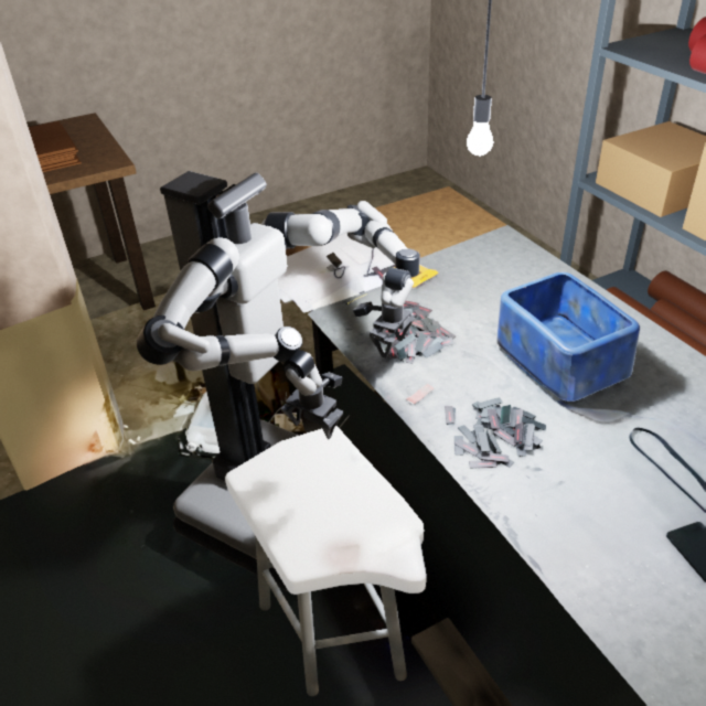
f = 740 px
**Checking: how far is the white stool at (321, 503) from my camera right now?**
1.84 m

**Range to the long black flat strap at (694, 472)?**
1.72 m

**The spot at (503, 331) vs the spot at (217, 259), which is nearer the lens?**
The spot at (217, 259)

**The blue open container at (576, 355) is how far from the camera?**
1.81 m

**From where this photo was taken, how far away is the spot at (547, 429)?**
1.86 m

